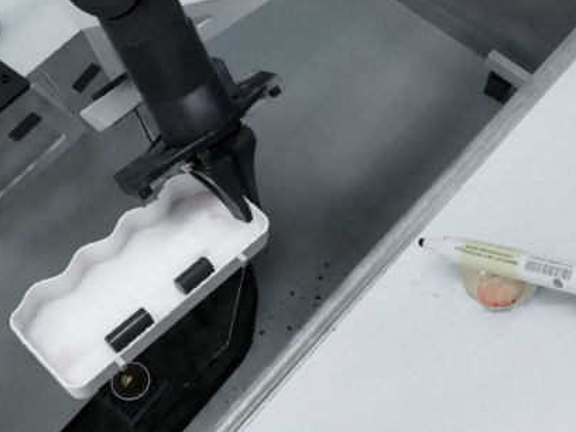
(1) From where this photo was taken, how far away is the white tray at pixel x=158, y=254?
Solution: 78.5 centimetres.
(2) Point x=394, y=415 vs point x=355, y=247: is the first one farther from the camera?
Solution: No
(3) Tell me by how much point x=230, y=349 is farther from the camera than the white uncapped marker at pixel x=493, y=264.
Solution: Just about 89.2 centimetres.
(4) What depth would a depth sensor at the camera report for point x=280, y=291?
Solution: Around 150.4 centimetres.
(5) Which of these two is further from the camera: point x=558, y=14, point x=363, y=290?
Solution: Farther: point x=558, y=14
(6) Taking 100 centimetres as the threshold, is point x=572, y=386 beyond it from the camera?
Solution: No
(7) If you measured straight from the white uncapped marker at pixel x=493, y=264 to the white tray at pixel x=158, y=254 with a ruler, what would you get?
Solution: It comes to 32.4 centimetres.
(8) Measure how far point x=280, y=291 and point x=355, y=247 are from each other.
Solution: I get 13.9 centimetres.
